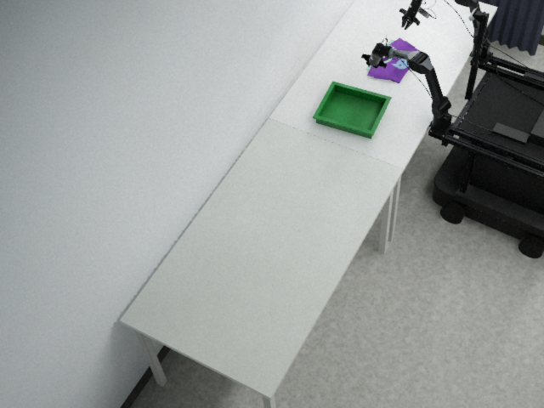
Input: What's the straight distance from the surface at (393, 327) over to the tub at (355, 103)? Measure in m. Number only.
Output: 1.26
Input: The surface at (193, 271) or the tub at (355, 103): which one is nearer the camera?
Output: surface at (193, 271)
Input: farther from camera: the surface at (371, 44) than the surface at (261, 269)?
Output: yes
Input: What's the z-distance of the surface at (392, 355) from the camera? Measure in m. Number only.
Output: 4.23
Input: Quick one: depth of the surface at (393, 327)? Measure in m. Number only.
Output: 4.33
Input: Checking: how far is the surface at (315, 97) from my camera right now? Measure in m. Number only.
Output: 4.36
